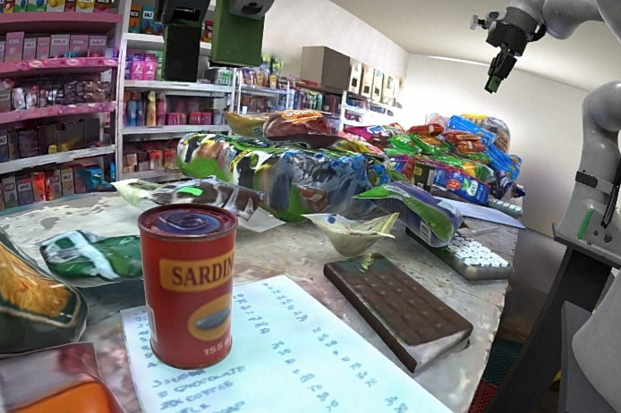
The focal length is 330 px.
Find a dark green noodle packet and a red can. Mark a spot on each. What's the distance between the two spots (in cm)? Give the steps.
Dark green noodle packet: at (33, 299), depth ≈ 16.5 cm
Red can: at (194, 257), depth ≈ 15.3 cm
Offset in the image plane ≈ 11.5 cm
Depth offset = 16.5 − 15.3 = 1.2 cm
Total distance = √(offset in the image plane² + depth offset²) = √(11.5² + 1.2²) = 11.6 cm
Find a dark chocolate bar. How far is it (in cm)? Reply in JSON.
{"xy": [367, 284], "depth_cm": 28.0}
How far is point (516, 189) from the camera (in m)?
0.849
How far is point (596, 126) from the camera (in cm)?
45.4
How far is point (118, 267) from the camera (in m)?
0.229
